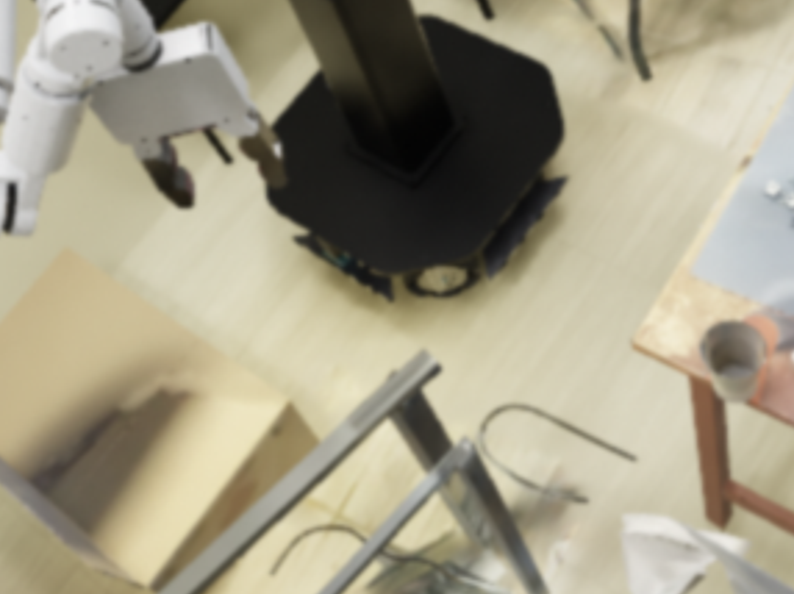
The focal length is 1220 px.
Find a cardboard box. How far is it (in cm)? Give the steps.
Position in the image: (123, 484)
Endpoints: (16, 499), (178, 322)
Size in the image = sqrt((178 - 16)^2 + (499 - 322)^2) = 240 px
True size ≈ 43.2 cm
Depth = focal length * true size / size in the image = 1220 * 43.2 / 240 = 219.6 cm
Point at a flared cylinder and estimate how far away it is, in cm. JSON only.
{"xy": [739, 359], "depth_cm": 138.3}
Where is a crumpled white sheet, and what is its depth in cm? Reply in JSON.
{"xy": [676, 573], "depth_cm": 129.2}
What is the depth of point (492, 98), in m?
2.304
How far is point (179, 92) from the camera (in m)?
1.274
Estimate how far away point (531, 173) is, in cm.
218.9
